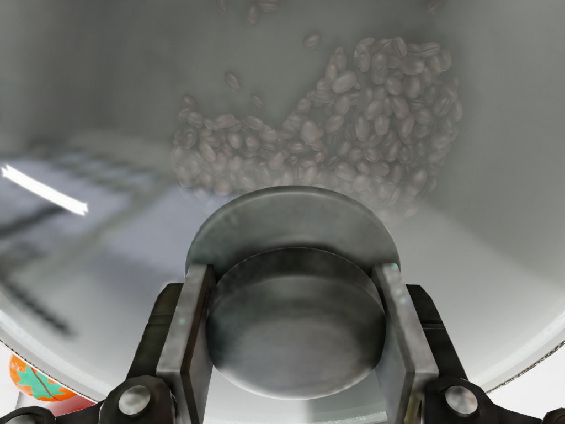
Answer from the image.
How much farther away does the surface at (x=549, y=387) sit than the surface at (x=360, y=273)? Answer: 26.7 centimetres
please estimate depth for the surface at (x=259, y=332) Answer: 9.0 centimetres
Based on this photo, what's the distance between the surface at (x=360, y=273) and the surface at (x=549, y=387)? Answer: 37.0 centimetres
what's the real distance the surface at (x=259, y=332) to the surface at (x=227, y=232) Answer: 2.7 centimetres
